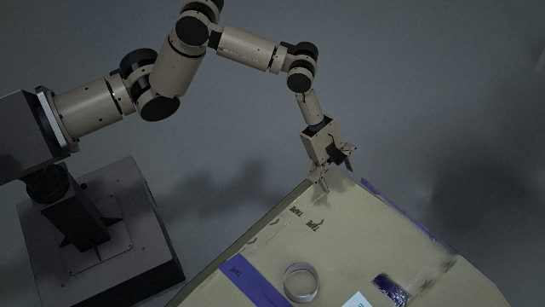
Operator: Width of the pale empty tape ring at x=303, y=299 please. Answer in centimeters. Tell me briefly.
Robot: 9 cm wide.
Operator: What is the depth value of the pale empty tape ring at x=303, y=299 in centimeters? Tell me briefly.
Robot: It's roughly 138 cm from the lens.
